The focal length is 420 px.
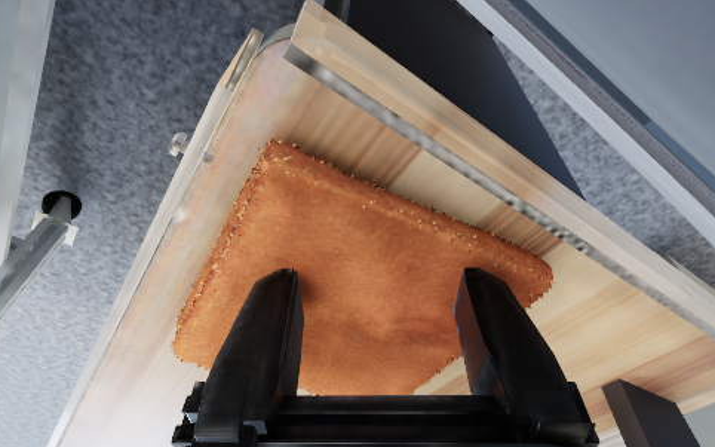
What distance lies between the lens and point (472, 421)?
0.336ft

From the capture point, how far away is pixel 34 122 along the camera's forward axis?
2.276 feet

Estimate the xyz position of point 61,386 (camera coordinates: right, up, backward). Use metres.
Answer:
(-0.887, -0.490, -1.262)

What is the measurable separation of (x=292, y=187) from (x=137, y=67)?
65.2 cm

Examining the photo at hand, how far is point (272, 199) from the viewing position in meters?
0.108

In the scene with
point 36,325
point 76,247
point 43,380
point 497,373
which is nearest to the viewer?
point 497,373

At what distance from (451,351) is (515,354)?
5.7 cm

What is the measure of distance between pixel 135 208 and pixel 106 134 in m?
0.160

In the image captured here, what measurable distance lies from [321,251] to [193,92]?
0.625 metres

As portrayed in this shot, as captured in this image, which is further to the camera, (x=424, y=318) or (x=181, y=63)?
(x=181, y=63)

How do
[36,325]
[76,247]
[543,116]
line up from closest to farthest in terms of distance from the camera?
[543,116] → [76,247] → [36,325]

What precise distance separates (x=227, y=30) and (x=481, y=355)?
61.6 cm

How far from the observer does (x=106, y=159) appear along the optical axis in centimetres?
73.9

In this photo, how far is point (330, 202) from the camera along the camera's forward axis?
113mm

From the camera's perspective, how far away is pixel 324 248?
124 millimetres

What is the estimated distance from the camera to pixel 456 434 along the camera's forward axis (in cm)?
9.7

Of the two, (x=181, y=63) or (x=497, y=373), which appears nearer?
(x=497, y=373)

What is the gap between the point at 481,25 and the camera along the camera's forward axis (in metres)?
0.590

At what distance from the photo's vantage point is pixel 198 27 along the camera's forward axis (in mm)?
595

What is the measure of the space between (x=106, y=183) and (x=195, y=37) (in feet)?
1.126

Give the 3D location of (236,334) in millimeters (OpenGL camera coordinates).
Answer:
(-32, -29, -110)

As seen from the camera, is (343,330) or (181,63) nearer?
(343,330)

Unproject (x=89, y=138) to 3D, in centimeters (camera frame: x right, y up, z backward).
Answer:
(-45.3, 14.3, -71.3)
